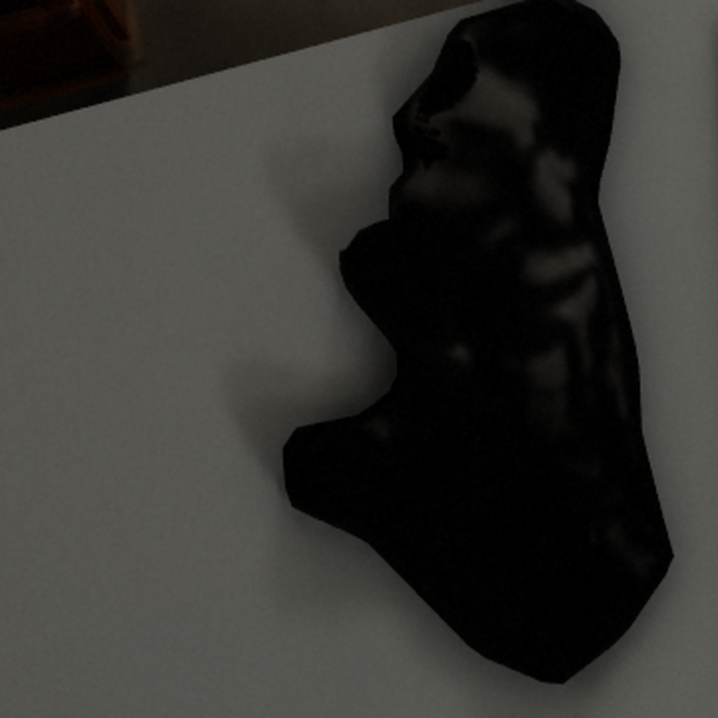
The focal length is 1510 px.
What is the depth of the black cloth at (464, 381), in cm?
43.0
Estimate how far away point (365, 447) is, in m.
0.422
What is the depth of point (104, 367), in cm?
45.5
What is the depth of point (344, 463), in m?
0.418
